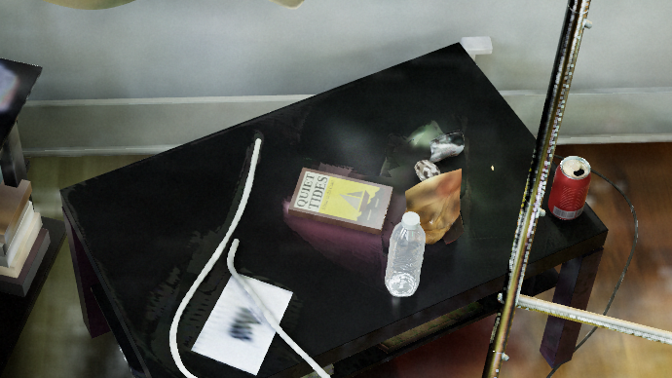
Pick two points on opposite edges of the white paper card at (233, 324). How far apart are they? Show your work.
Real span ≈ 12.2 cm
Endpoints: (211, 312), (269, 343)
Span in pixels = √((269 - 211)² + (343 - 312)²) = 66 px
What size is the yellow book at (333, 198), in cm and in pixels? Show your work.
Real span ≈ 17.9 cm
Endpoints: (295, 190), (387, 211)
Span in pixels = √((387 - 295)² + (211 - 190)²) = 94 px
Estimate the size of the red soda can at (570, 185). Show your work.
Real span ≈ 12.6 cm
Endpoints: (562, 218), (578, 156)
Span in pixels = √((578 - 562)² + (218 - 156)²) = 64 px
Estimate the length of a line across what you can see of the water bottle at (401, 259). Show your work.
Real span ≈ 6.1 cm
Endpoints: (387, 258), (421, 262)
Span in pixels = √((421 - 387)² + (262 - 258)²) = 34 px
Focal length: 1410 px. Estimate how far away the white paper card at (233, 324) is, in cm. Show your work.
Distance = focal length · real span / span in pixels = 1410 · 12.2 / 66 = 260.6 cm
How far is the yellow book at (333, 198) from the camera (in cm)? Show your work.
Distance = focal length · real span / span in pixels = 1410 · 17.9 / 94 = 268.5 cm
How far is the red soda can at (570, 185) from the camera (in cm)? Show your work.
Distance = focal length · real span / span in pixels = 1410 · 12.6 / 64 = 277.6 cm
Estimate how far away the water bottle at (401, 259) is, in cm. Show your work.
Distance = focal length · real span / span in pixels = 1410 · 6.1 / 34 = 253.0 cm
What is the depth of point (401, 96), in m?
2.88
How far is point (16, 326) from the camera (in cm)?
297.2
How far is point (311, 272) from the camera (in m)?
2.58
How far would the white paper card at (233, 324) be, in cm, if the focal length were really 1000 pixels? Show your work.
Distance = focal length · real span / span in pixels = 1000 · 12.2 / 66 = 184.8 cm
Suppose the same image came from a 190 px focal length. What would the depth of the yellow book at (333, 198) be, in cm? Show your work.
Distance = focal length · real span / span in pixels = 190 · 17.9 / 94 = 36.2 cm
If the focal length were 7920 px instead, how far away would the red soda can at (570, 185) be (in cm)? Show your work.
Distance = focal length · real span / span in pixels = 7920 · 12.6 / 64 = 1559.2 cm
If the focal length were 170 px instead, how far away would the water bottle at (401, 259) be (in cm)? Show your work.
Distance = focal length · real span / span in pixels = 170 · 6.1 / 34 = 30.5 cm
